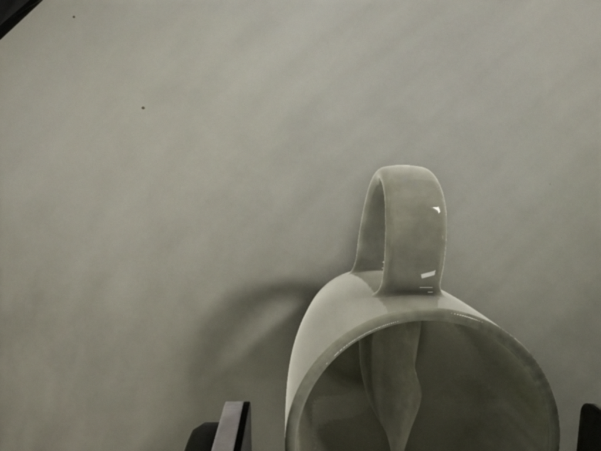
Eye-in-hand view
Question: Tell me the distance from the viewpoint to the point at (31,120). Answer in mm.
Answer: 230 mm

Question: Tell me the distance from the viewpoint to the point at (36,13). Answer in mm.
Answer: 226 mm

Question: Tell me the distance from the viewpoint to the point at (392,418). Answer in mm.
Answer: 175 mm

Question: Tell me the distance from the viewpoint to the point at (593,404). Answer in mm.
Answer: 143 mm

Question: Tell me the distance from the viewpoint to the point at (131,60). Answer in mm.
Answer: 229 mm

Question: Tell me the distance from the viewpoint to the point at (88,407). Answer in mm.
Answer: 245 mm

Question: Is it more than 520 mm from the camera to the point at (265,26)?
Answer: no

